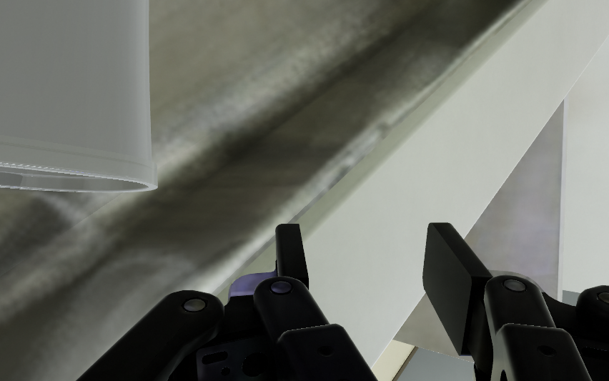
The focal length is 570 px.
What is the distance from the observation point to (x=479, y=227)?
754mm

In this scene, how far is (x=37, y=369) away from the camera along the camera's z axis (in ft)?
0.738

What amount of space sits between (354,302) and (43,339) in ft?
0.490

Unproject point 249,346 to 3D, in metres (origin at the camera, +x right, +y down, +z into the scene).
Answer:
(-0.011, 0.032, 0.119)

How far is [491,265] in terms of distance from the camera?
0.748m

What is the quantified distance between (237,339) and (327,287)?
0.547 ft

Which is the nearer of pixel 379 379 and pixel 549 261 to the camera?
pixel 549 261

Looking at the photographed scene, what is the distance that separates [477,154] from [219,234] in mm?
211

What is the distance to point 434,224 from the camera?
0.548 feet

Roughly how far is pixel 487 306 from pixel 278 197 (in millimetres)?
180

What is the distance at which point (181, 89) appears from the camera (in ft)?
1.226

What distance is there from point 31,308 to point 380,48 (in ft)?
1.114

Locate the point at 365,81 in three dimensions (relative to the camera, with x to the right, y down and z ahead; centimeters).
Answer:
(4.5, -8.0, 41.8)

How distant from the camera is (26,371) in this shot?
226mm

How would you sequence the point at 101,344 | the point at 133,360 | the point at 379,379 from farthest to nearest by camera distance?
the point at 379,379 > the point at 101,344 > the point at 133,360

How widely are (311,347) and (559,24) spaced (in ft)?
1.667

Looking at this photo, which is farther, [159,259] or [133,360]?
[159,259]

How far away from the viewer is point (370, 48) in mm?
486

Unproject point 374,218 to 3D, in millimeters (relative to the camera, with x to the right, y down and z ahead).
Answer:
(38, 15, 309)

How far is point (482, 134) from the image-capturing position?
0.408 meters

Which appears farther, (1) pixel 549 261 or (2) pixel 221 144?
(1) pixel 549 261

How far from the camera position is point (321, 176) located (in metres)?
0.306

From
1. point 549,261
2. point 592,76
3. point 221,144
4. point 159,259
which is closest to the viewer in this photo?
point 159,259
